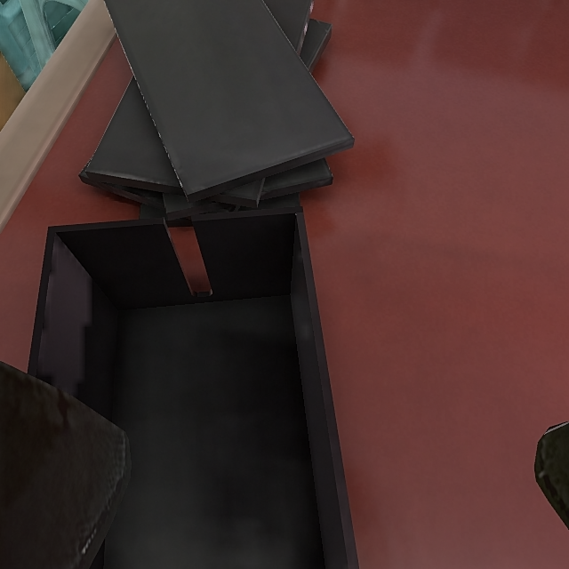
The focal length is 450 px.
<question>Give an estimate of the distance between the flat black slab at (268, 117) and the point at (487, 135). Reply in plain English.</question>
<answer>About 14.9 centimetres, straight-line.</answer>
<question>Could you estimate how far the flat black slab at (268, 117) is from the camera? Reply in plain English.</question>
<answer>Roughly 22.7 centimetres from the viewpoint.</answer>
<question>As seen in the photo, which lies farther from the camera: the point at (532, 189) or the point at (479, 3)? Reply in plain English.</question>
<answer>I'd go with the point at (479, 3).</answer>
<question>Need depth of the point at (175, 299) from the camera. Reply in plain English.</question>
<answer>It's 22.0 centimetres away.</answer>
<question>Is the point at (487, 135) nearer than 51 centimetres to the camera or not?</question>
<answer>yes</answer>
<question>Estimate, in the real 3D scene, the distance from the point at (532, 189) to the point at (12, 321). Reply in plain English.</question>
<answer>Just about 29.5 centimetres.</answer>
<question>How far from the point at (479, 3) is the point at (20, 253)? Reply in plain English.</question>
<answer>About 36.8 centimetres.</answer>
